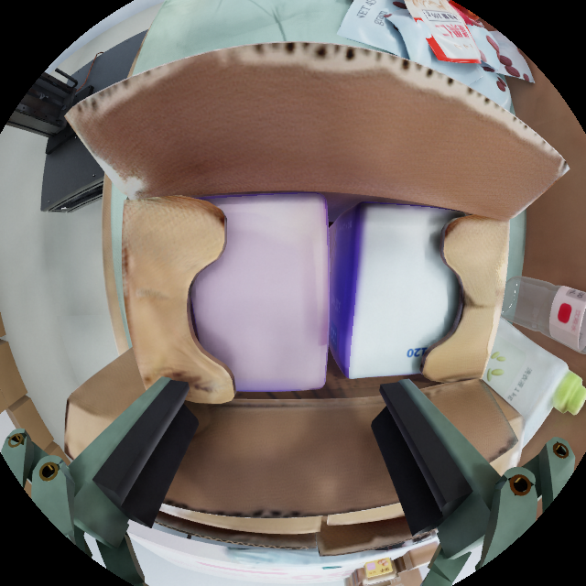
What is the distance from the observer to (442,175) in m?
0.07

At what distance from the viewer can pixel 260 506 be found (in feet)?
0.21

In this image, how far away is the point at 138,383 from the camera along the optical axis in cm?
15.8

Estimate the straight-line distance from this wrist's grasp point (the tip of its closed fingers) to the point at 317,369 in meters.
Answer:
0.03

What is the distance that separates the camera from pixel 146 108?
43 millimetres

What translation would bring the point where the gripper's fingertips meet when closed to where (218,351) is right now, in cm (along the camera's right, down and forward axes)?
(-3.4, -1.1, 2.4)

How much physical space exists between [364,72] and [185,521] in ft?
0.88

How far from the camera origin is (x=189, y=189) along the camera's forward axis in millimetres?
82

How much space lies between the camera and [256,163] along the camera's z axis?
0.07 meters

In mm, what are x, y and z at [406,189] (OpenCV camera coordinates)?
(47, -43, 81)

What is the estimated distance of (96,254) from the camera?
0.74 metres

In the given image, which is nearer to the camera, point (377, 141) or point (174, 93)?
point (174, 93)

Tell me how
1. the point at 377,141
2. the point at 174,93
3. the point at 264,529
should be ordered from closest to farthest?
the point at 174,93, the point at 377,141, the point at 264,529

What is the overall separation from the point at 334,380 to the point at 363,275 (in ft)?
0.22

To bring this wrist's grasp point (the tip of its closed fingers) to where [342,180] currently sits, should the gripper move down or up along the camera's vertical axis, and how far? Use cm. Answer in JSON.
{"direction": "up", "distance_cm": 8.4}

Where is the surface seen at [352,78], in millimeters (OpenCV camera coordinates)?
(16, -58, 41)

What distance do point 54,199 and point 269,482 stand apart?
782 millimetres

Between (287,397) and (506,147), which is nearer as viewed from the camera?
(506,147)

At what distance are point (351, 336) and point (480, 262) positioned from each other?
85 mm

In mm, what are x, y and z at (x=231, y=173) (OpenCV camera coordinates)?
(-23, -45, 76)

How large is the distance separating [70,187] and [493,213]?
0.76m

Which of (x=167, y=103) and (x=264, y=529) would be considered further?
(x=264, y=529)

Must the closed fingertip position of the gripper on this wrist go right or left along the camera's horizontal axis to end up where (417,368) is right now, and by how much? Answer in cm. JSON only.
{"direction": "right", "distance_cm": 7.9}

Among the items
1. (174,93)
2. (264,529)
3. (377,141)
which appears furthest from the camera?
(264,529)

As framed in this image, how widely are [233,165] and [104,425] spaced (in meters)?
0.18

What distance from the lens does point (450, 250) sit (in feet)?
0.31

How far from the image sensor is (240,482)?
74 millimetres
